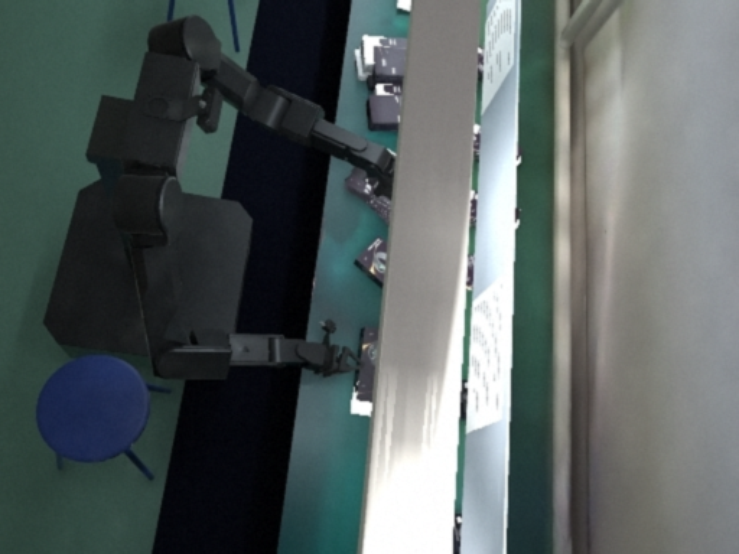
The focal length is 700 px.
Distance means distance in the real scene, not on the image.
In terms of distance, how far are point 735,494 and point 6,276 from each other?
7.831 ft

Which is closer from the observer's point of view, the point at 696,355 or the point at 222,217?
the point at 696,355

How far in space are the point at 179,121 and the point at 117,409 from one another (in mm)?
967

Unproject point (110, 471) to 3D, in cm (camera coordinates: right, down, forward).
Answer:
(-88.5, 66.3, 239.6)

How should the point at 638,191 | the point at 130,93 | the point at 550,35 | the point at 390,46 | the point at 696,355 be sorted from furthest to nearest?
1. the point at 130,93
2. the point at 550,35
3. the point at 390,46
4. the point at 638,191
5. the point at 696,355

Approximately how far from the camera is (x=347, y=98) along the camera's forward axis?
7.148 ft

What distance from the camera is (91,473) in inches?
93.78

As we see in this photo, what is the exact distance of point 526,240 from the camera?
2187mm

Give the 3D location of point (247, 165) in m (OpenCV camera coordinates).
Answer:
(-0.499, -0.458, 2.872)

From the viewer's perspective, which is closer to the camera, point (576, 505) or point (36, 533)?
point (576, 505)

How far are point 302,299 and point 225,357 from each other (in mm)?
1116

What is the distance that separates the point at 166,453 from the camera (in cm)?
244.9

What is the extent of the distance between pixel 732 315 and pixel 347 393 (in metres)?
0.94

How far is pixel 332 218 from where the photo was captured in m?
2.03

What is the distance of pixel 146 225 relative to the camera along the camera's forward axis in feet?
4.60

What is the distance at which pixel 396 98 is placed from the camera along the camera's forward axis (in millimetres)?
2153

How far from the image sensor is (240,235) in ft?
8.20
